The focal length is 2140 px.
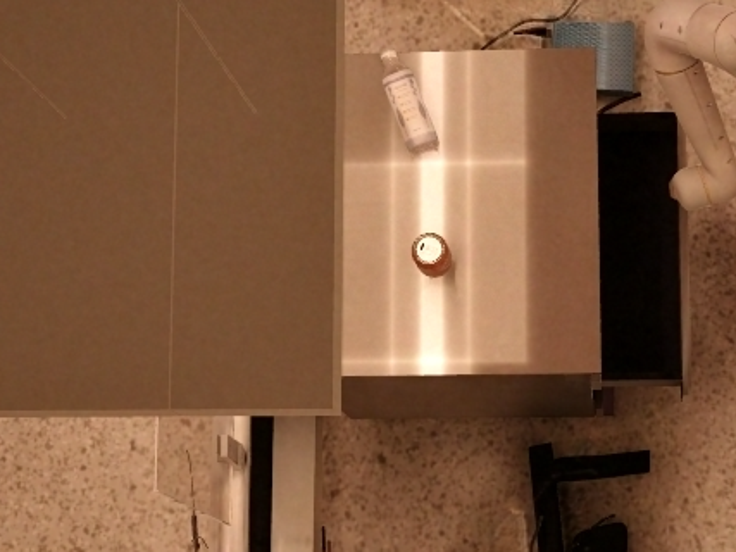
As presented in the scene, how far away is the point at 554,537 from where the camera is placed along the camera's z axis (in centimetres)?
461.5

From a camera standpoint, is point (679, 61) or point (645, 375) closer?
point (679, 61)

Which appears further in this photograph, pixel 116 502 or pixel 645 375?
pixel 116 502

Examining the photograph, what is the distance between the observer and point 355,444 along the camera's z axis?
4.75m

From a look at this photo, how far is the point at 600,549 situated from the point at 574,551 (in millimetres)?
56

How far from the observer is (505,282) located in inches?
154.16

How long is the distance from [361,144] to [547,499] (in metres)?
1.05

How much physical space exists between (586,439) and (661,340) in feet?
1.40

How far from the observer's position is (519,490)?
469.0 cm

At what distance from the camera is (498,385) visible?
4076 mm

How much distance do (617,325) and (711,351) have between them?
41.2cm

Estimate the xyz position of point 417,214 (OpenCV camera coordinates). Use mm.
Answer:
(92, -113, 3956)

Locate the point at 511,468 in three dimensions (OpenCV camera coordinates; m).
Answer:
(0.314, 0.422, 4.701)

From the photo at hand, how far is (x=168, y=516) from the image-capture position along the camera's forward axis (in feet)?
15.65

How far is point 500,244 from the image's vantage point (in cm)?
392.9

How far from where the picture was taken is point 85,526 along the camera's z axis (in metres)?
4.79

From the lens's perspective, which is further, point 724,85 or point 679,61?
point 724,85
